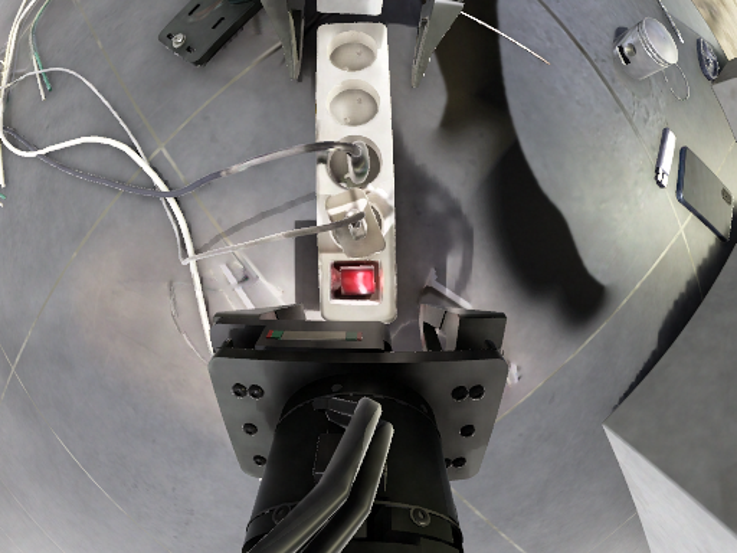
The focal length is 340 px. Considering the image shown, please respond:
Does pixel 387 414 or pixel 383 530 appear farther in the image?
pixel 387 414

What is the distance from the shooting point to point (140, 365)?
0.912 feet

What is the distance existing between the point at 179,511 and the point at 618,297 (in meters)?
0.570

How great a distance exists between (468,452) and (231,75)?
1.072 feet

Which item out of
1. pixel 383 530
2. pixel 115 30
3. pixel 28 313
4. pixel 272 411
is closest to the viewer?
pixel 383 530

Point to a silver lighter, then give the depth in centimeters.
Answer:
[659,169], 26.2 centimeters

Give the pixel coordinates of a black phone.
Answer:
[691,173]

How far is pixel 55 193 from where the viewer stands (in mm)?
252

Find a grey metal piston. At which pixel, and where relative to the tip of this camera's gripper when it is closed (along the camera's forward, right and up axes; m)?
[647, 43], offset (-0.005, 0.290, 0.262)

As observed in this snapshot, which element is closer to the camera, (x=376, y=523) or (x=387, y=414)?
(x=376, y=523)

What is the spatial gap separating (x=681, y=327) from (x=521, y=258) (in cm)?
27.9

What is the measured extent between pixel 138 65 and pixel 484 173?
359 millimetres

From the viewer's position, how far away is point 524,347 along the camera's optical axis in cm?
28.8

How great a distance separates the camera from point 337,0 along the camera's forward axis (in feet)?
0.413

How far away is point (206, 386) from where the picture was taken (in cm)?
28.2

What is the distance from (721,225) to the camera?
271 mm

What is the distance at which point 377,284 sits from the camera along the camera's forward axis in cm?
24.9

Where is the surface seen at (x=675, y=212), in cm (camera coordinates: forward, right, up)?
(27.8, 36.6, 7.6)

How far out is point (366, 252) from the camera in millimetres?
177

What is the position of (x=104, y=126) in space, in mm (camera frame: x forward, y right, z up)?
(247, -271, 155)
